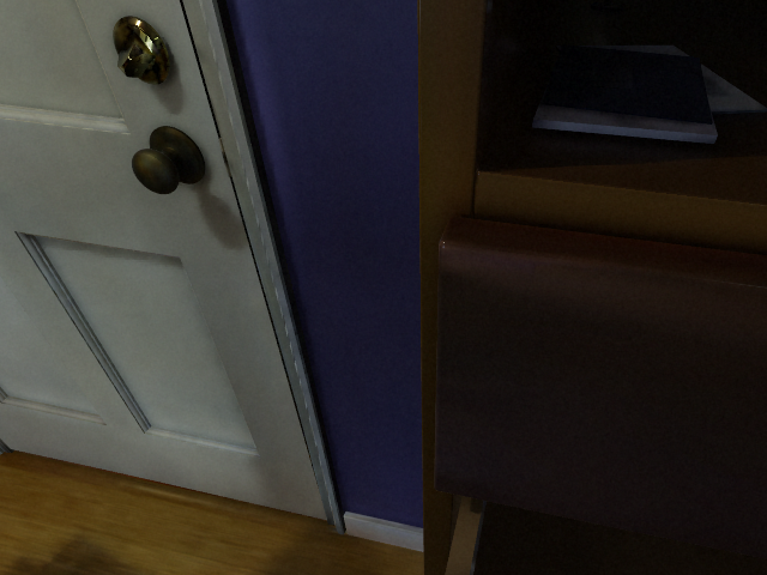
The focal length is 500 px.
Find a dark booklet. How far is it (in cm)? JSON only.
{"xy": [644, 79], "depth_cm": 17.8}
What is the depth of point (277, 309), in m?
0.76
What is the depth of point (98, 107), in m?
0.61
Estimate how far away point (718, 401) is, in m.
0.14
